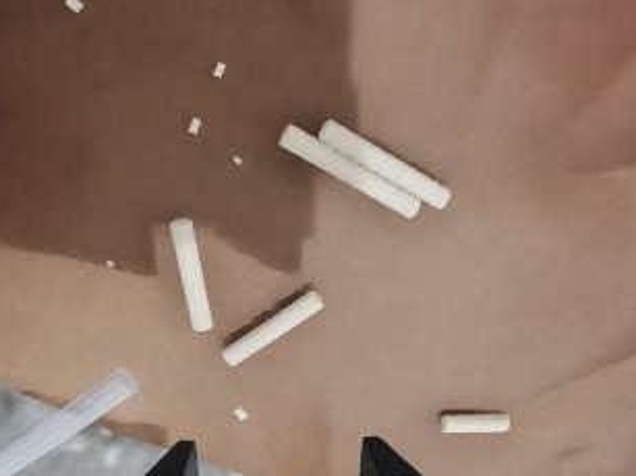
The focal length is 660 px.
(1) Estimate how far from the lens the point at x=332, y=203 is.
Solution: From where the picture was taken, the point at x=332, y=203 is about 14.2 centimetres away.
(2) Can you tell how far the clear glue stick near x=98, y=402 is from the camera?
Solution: The camera depth at the clear glue stick near x=98, y=402 is 15.2 centimetres.
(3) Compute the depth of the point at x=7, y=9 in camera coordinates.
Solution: Relative to the camera, the point at x=7, y=9 sits at a depth of 11.9 centimetres.
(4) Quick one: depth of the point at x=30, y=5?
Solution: The camera sees the point at x=30, y=5 at a depth of 12.0 centimetres.
